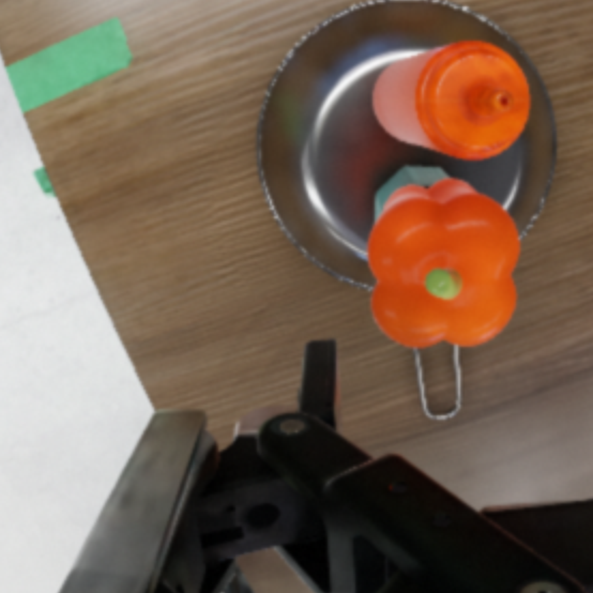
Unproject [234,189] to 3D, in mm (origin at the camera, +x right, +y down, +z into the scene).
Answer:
(-28, -48, 307)

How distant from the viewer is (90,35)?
284 millimetres

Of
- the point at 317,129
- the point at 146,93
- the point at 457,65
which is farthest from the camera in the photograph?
the point at 146,93

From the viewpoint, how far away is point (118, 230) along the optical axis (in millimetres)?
316

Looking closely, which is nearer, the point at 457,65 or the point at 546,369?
the point at 457,65

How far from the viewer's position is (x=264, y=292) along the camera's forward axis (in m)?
0.324

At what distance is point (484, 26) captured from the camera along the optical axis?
0.893 feet

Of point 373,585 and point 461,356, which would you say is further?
point 461,356

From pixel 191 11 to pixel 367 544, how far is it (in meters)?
0.250

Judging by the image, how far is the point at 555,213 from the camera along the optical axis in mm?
304

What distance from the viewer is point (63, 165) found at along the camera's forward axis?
1.003 feet

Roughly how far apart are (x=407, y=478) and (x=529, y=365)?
26.2 cm

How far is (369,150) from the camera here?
27.4 centimetres

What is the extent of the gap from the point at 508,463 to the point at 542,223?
0.133 m

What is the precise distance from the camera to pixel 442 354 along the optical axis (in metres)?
0.332

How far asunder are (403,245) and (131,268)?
0.564 feet

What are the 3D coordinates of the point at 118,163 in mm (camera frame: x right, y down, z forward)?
(-82, -60, 305)
